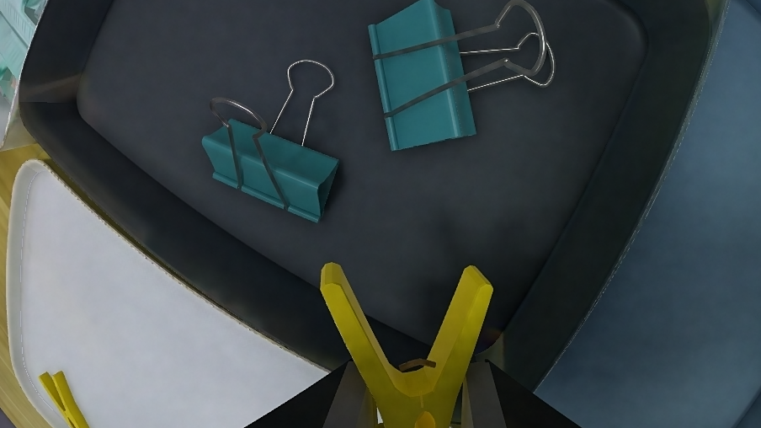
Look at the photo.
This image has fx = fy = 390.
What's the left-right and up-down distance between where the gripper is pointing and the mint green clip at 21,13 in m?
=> The move is 0.257 m to the left and 0.154 m up.
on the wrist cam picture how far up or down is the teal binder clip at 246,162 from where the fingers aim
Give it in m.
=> Moving 0.060 m up aligns it.
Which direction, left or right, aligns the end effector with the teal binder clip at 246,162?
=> I'd say left.
